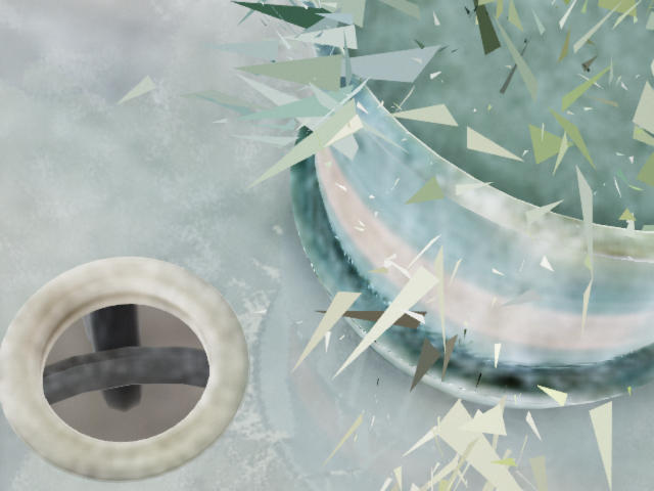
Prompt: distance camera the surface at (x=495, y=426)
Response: 201 millimetres.

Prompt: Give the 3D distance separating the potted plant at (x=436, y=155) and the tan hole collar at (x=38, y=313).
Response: 138 millimetres.

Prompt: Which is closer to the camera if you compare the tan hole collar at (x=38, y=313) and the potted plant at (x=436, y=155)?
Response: The potted plant.

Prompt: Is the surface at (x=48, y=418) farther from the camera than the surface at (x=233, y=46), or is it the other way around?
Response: The surface at (x=48, y=418).

